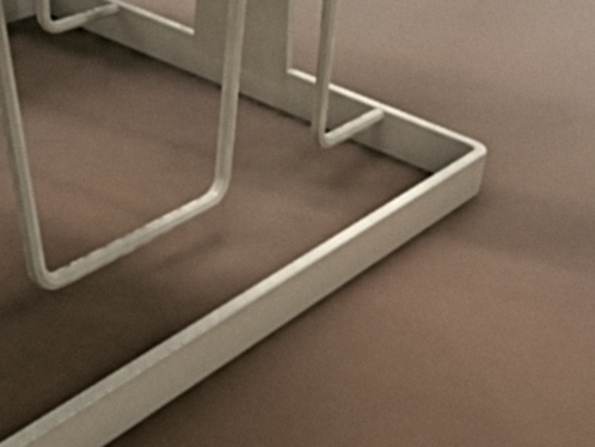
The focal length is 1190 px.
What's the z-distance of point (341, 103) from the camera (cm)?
25.4 cm or so.
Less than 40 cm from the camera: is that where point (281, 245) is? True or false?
true
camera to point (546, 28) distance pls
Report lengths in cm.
It's about 33.4 cm away.
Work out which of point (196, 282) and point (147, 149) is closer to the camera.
Closer: point (196, 282)
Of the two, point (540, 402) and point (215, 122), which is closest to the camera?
The nearer one is point (540, 402).
